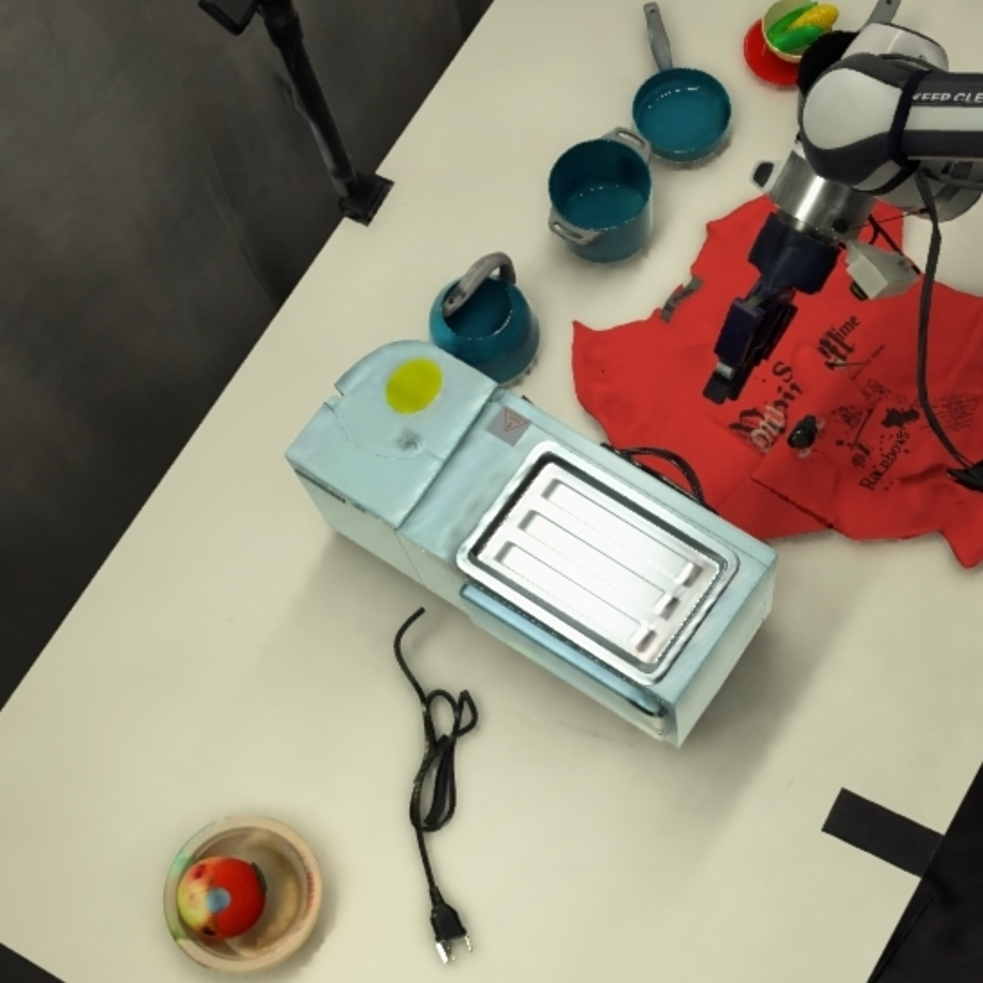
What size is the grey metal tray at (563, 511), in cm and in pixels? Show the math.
Real span ≈ 22.9 cm
Edge pixels: (497, 496), (700, 626)
Span in pixels = √((700 - 497)² + (626 - 496)²) = 241 px
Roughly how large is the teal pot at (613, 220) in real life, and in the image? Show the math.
Real span ≈ 13.4 cm
Edge pixels: (600, 138), (600, 263)
Span in pixels = 263 - 138 = 125 px
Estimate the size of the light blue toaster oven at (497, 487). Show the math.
Real span ≈ 47.0 cm
Edge pixels: (336, 381), (743, 649)
Span in pixels = √((743 - 336)² + (649 - 381)²) = 487 px
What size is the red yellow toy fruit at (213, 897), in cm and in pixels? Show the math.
Real span ≈ 8.3 cm
Edge pixels: (177, 897), (265, 897)
Span in pixels = 265 - 177 = 88 px
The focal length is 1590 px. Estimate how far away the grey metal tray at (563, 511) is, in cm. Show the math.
Distance = focal length × real span / span in pixels = 1590 × 22.9 / 241 = 151.1 cm
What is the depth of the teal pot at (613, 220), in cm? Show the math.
Distance = focal length × real span / span in pixels = 1590 × 13.4 / 125 = 170.4 cm
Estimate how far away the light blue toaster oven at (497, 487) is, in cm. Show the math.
Distance = focal length × real span / span in pixels = 1590 × 47.0 / 487 = 153.4 cm
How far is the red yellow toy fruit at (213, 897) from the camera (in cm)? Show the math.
Distance = focal length × real span / span in pixels = 1590 × 8.3 / 88 = 150.0 cm
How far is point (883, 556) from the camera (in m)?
1.688
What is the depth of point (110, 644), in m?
1.691
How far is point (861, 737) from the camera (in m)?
1.634
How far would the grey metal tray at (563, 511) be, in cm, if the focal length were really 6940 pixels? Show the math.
Distance = focal length × real span / span in pixels = 6940 × 22.9 / 241 = 659.4 cm
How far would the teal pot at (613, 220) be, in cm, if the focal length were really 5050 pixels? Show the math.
Distance = focal length × real span / span in pixels = 5050 × 13.4 / 125 = 541.4 cm
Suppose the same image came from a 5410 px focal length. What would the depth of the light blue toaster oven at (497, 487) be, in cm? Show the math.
Distance = focal length × real span / span in pixels = 5410 × 47.0 / 487 = 522.1 cm
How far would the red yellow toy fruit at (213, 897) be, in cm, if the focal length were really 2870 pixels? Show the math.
Distance = focal length × real span / span in pixels = 2870 × 8.3 / 88 = 270.7 cm
